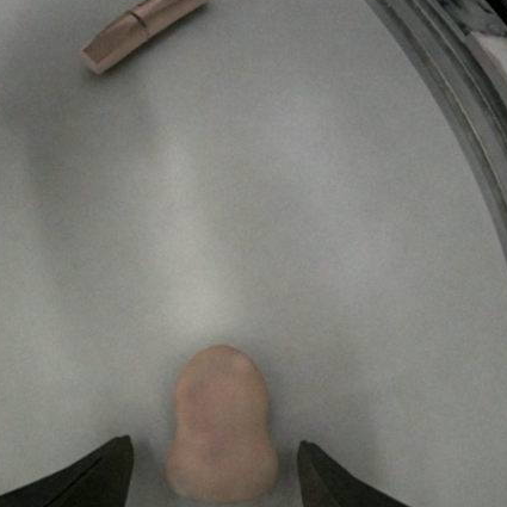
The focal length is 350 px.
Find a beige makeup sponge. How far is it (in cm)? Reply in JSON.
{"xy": [221, 443], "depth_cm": 10.0}
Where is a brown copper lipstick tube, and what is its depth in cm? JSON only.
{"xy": [100, 48], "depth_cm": 13.0}
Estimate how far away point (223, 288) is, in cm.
13.8
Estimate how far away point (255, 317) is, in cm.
13.7
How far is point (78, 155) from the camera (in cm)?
14.2
